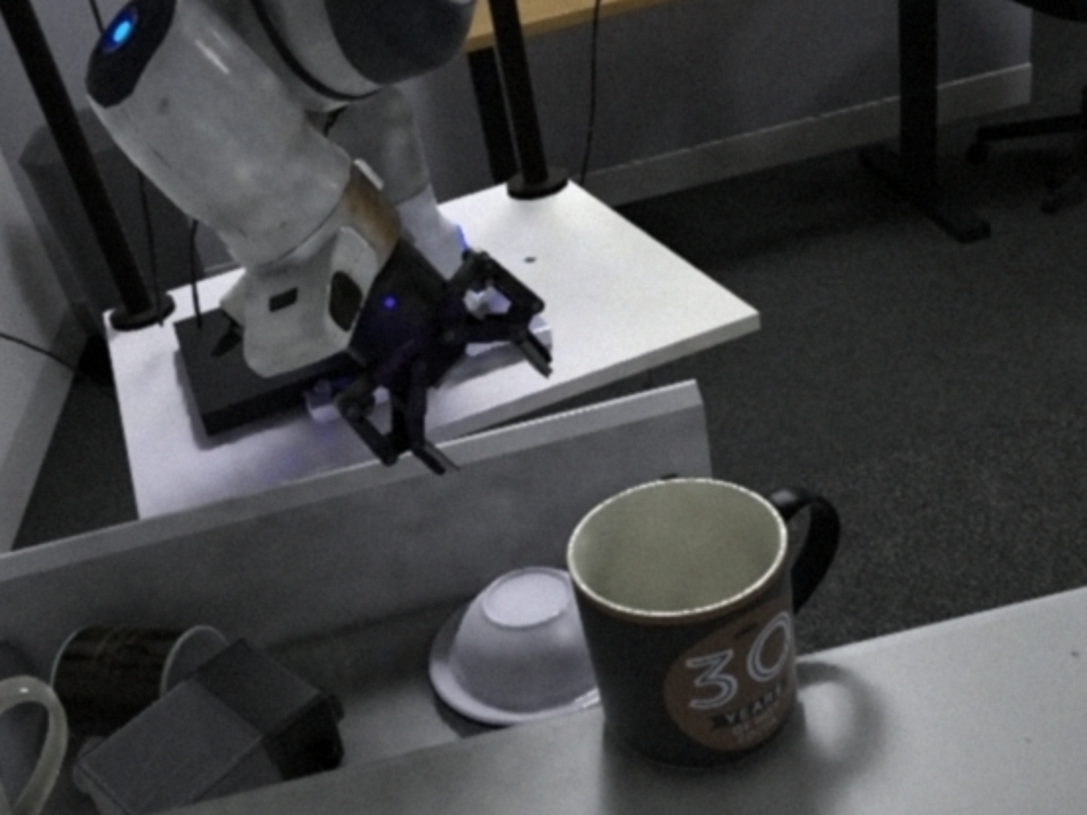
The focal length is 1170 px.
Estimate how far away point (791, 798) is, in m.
0.479
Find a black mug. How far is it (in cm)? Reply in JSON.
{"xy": [690, 678], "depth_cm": 46.7}
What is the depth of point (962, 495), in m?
1.970
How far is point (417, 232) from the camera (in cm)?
109.0
